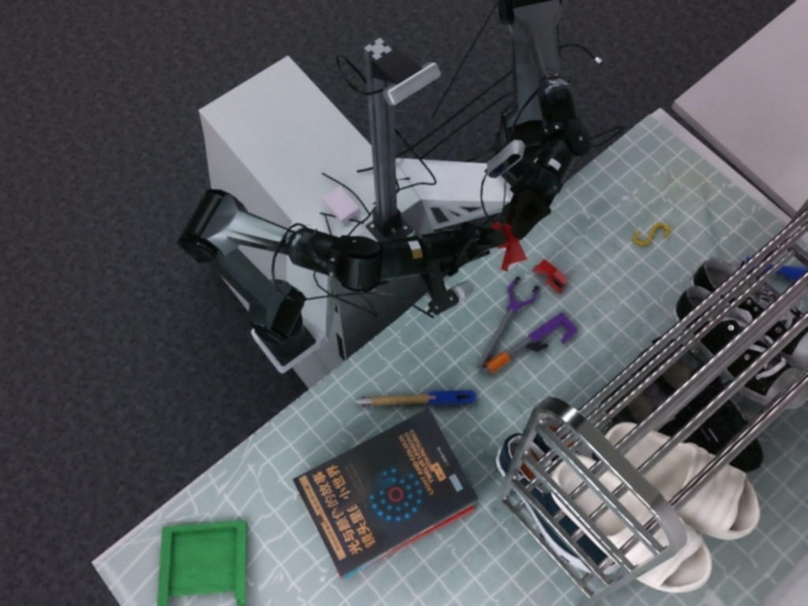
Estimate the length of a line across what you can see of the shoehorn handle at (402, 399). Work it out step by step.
Real size ≈ 22.0 cm
Edge pixels: (355, 401), (475, 396)
Size in the image = √((475 − 355)² + (401 − 396)²) = 120 px
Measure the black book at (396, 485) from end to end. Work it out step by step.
Real size ≈ 25.8 cm
Edge pixels: (316, 528), (455, 455)
Size in the image = √((455 − 316)² + (528 − 455)²) = 157 px
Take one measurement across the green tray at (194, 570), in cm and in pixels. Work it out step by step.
Real size ≈ 15.0 cm
Edge pixels: (159, 562), (246, 562)
Size in the image = 246 − 159 = 87 px
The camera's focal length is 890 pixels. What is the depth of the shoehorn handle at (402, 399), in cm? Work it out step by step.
Distance = focal length × real size / size in the image = 890 × 22.0 / 120 = 163.2 cm
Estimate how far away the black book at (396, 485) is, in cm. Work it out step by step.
Distance = focal length × real size / size in the image = 890 × 25.8 / 157 = 146.3 cm
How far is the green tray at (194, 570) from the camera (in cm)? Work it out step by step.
Distance = focal length × real size / size in the image = 890 × 15.0 / 87 = 153.4 cm
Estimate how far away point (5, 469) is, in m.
2.365
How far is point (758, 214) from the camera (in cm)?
179.2
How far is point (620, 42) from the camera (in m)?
2.922
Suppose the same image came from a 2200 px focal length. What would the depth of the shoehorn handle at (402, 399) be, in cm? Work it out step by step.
Distance = focal length × real size / size in the image = 2200 × 22.0 / 120 = 403.3 cm
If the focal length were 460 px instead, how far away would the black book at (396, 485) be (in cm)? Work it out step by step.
Distance = focal length × real size / size in the image = 460 × 25.8 / 157 = 75.6 cm
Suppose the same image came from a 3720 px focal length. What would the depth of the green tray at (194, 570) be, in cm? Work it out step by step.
Distance = focal length × real size / size in the image = 3720 × 15.0 / 87 = 641.4 cm
